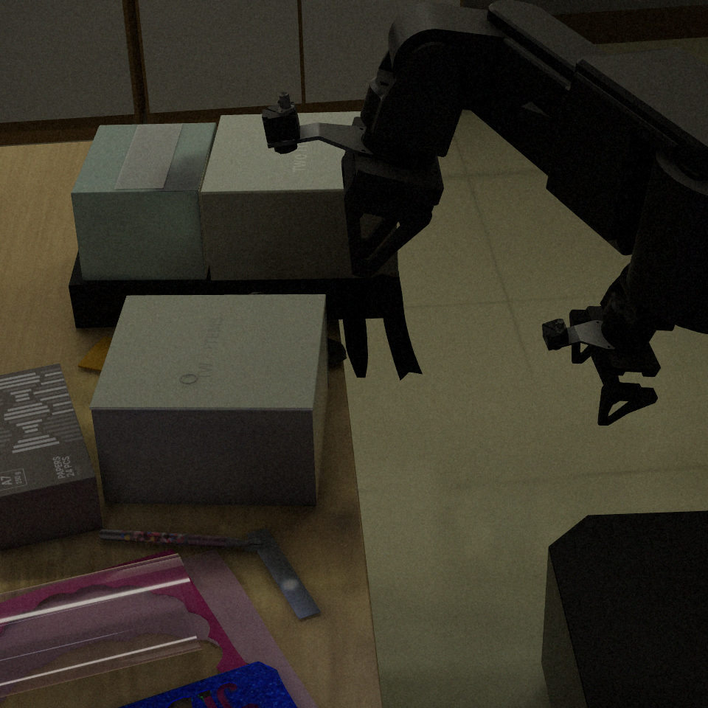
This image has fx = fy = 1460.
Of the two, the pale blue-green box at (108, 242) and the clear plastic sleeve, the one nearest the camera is the clear plastic sleeve.
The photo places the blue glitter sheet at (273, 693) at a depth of 3.5 feet.
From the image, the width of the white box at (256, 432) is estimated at 0.7 feet.
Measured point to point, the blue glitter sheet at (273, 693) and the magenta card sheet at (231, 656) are 0.2 feet apart.
